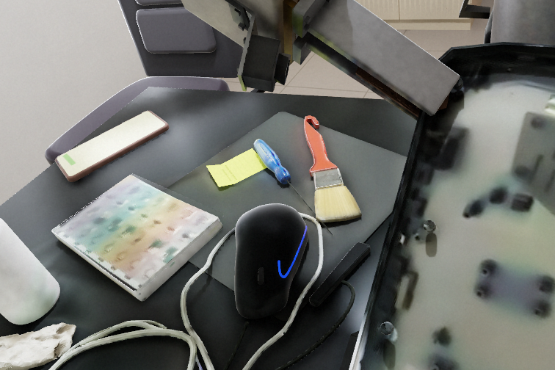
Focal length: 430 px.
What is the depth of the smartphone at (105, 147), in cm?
59.7
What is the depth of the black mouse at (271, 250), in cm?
39.9
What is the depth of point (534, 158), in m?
0.215
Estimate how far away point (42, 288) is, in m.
0.416
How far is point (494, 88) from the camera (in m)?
0.232
